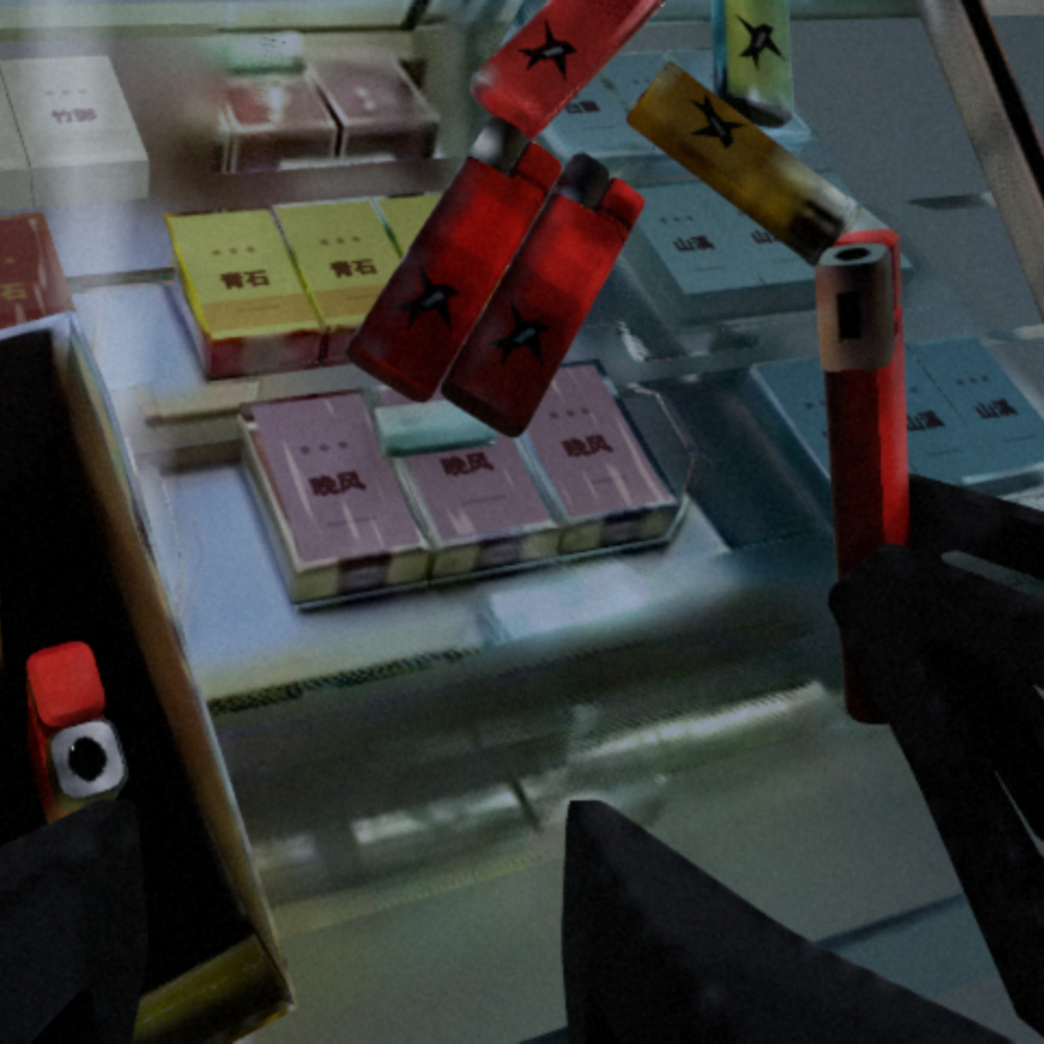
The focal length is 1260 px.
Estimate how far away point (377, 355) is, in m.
0.293
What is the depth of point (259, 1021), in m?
0.233
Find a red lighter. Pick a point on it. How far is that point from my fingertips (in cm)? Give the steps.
Where the fingertips would meet: at (353, 871), depth ≈ 9.8 cm
Red lighter: at (862, 309), depth ≈ 18.1 cm
Forward = object depth - fingertip depth = 18.1 - 9.8 = 8.3 cm
Right of the fingertips ≈ 6.8 cm
Down from the fingertips ≈ -5.8 cm
Distance = √(forward² + right² + down²) = √(8.3² + 6.8² + (-5.8)²) = 12.2 cm
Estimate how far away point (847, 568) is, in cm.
20.1
